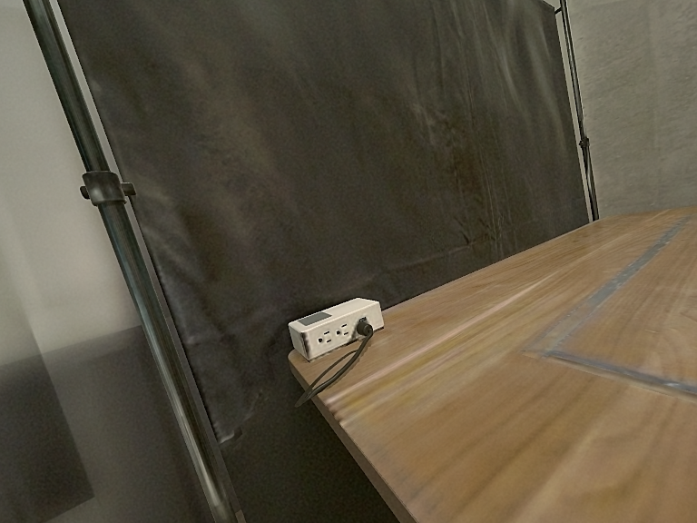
When the white power outlet box at (317,334) and point (117,225) are compared by camera distance, the farther is the white power outlet box at (317,334).
The camera sees point (289,99) at a depth of 384mm.
The estimated depth of point (350,310) from the camera is 403mm.
Looking through the camera, point (612,351) is about 250mm away.
From where the picture was taken, point (466,40) is about 653mm away.
